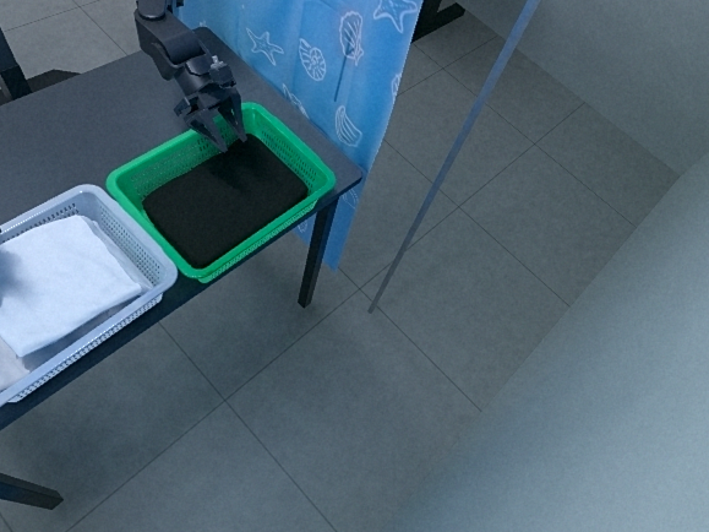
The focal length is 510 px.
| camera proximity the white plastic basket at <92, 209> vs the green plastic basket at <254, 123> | the white plastic basket |
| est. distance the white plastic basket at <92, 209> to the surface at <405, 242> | 77.6 centimetres |
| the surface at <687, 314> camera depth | 82.2 centimetres |
